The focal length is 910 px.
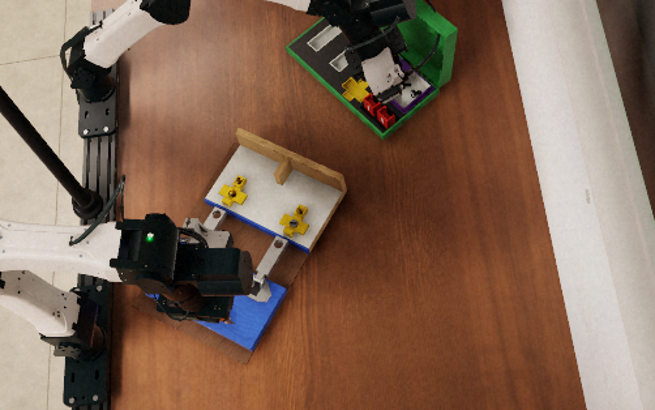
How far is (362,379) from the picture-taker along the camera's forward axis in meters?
1.431

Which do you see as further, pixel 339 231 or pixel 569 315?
pixel 339 231

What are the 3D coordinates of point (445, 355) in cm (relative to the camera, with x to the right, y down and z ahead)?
(18.4, 23.5, 143.0)

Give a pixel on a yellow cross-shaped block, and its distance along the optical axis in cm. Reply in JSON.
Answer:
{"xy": [285, 221], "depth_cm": 153.1}

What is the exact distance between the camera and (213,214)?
5.074 ft

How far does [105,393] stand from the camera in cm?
144.0

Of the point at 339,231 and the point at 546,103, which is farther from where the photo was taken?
the point at 339,231

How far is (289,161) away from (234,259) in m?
0.454

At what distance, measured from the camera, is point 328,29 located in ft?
5.603

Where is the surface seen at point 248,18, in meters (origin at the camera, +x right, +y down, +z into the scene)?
(-0.153, -0.360, 1.755)

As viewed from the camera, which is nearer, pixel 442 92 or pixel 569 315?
pixel 569 315

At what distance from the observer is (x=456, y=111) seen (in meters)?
1.611

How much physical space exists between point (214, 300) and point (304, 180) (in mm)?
390

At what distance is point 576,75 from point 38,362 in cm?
165.2

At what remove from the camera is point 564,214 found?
1.346 metres

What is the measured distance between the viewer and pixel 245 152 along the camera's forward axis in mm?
1605

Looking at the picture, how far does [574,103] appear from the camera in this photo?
116.8 cm

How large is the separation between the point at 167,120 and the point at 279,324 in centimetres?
45.6

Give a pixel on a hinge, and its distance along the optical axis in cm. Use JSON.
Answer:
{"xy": [274, 253], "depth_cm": 149.6}
